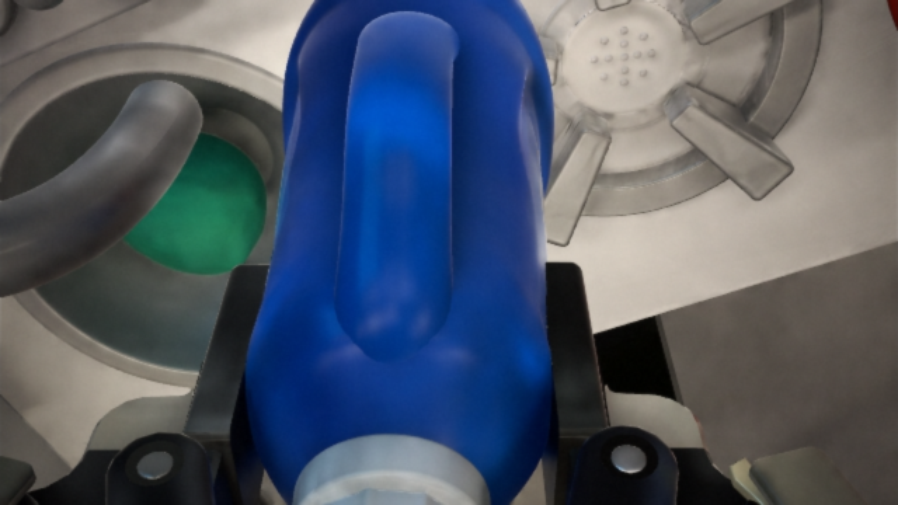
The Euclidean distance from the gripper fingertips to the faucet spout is 8 cm.
